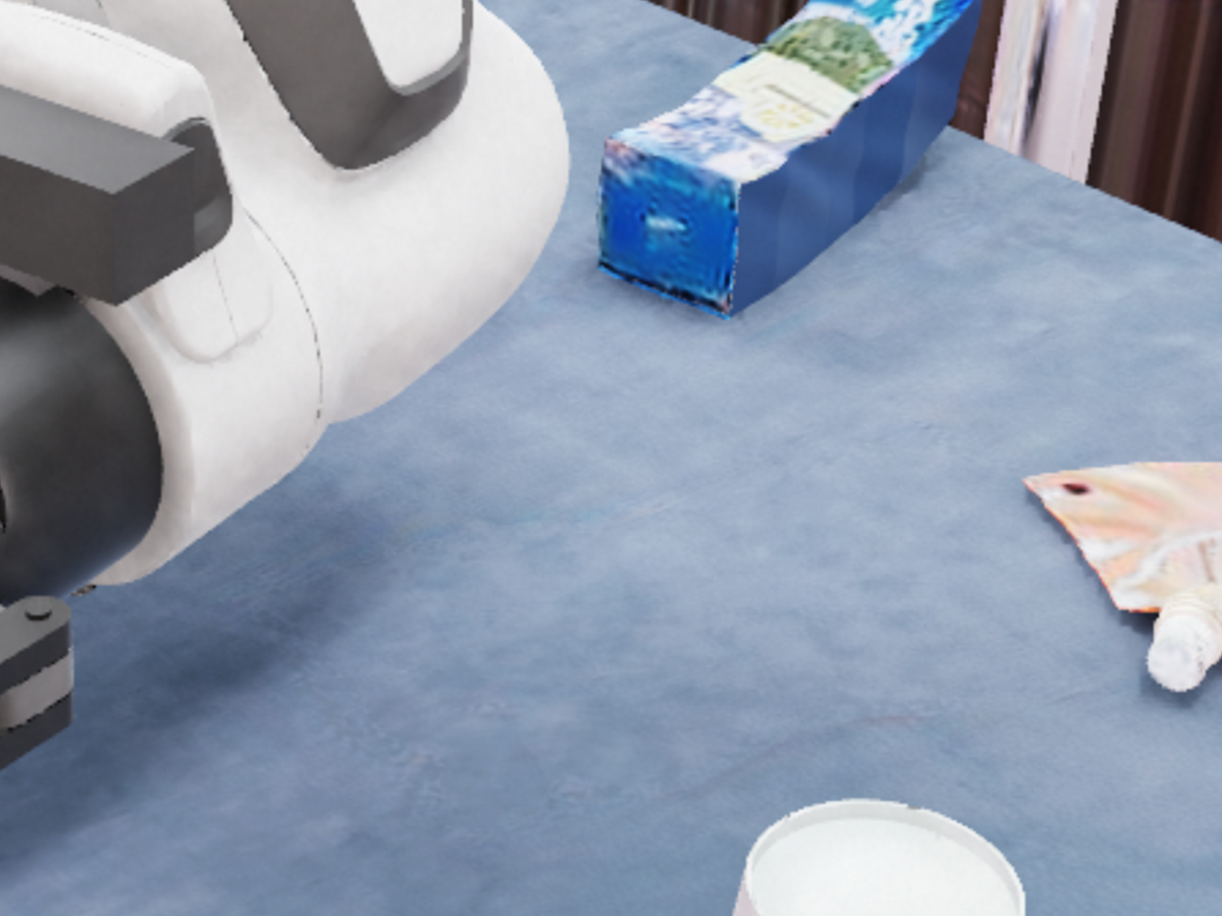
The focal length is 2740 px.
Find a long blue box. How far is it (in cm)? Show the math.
Position in the image: (788, 149)
Edges: (740, 59), (858, 221)
Size in the image = sqrt((858 - 740)^2 + (221 - 59)^2) = 200 px
Physical size: about 7.0 cm
Depth = focal length * physical size / size in the image = 2740 * 7.0 / 200 = 95.9 cm
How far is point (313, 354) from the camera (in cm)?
61.8
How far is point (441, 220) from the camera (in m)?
0.658
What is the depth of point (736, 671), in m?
0.710
